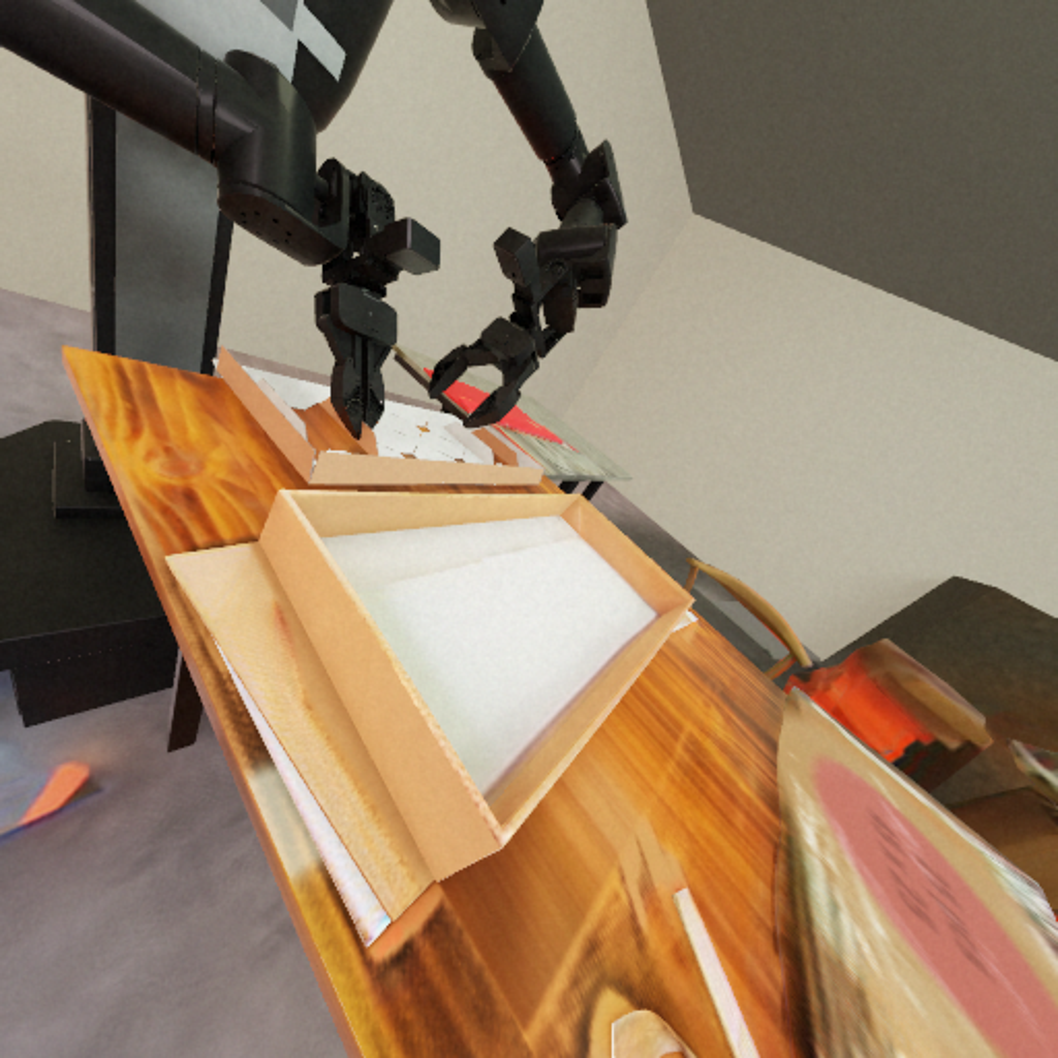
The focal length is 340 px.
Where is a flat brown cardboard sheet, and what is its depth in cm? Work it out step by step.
Pixel: (308, 728)
Endpoints: (211, 549), (424, 890)
Apparent size = sqrt((424 - 211)^2 + (890 - 549)^2) = 402 px
Actual size ≈ 25.3 cm
Depth = focal length * actual size / apparent size = 340 * 25.3 / 402 = 21.4 cm
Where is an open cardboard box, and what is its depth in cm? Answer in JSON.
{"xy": [443, 612], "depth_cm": 31.8}
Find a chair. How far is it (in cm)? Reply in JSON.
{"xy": [769, 614], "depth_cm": 114.3}
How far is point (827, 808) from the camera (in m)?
0.411
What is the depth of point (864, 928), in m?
0.298
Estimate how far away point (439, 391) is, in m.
0.536
